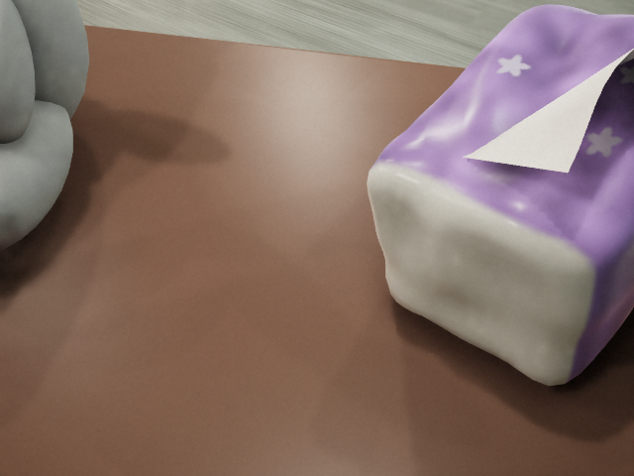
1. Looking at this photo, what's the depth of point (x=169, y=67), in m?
0.445
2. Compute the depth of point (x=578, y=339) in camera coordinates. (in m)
0.240
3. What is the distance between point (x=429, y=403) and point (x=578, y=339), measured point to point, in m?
0.063
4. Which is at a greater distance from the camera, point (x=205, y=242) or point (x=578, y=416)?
point (x=205, y=242)
